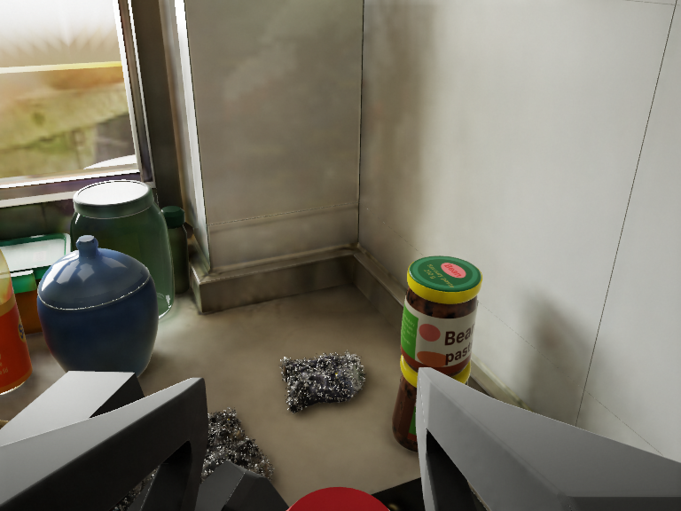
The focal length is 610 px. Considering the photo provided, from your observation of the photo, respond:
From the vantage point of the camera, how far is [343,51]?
0.752 m

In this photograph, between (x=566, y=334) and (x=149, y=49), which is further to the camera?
(x=149, y=49)

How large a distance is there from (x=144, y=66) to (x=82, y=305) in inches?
12.94

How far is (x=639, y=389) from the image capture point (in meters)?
0.440

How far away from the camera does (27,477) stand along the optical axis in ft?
0.214

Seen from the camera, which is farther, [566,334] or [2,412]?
[2,412]

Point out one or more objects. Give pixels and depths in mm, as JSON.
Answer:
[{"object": "grey steel wool scrubber", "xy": [316, 379], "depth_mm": 655}, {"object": "blue lidded jar", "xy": [103, 329], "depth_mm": 608}]

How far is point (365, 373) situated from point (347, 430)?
94 mm

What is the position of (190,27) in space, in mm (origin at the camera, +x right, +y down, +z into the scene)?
(-166, -251, 671)

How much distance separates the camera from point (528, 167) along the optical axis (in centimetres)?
51.0

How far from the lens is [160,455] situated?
0.100 meters

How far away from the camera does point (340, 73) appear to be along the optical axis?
30.00 inches

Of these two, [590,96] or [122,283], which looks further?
[122,283]

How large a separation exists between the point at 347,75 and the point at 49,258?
43.3cm

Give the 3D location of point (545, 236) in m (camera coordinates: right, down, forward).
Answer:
(0.170, -0.016, 0.505)

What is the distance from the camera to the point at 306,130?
2.548ft

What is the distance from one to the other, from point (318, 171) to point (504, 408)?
2.410ft

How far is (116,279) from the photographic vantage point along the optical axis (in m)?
0.618
